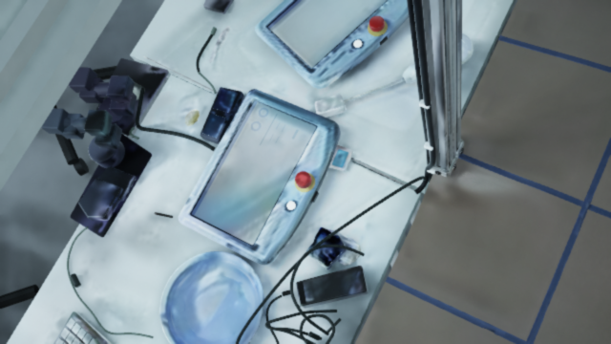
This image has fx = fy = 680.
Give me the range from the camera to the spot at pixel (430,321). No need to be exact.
Approx. 1.1 metres

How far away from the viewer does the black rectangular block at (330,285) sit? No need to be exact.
Approx. 1.2 metres

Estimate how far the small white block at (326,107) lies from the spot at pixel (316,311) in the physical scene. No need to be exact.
Approx. 0.4 metres

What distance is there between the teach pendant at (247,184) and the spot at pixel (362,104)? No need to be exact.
Approx. 0.3 metres

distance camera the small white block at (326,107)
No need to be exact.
Approx. 1.3 metres

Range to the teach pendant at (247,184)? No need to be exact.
Approx. 1.3 metres

